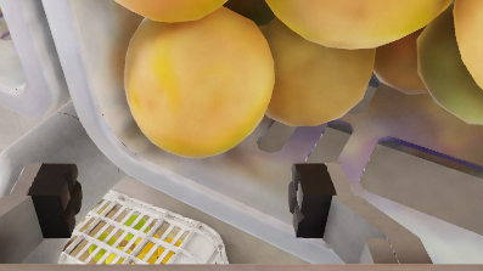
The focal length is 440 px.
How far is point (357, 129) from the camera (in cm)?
20.6
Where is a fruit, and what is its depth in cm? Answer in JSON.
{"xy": [197, 69], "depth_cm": 15.6}
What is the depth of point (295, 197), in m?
0.138
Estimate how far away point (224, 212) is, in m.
0.182
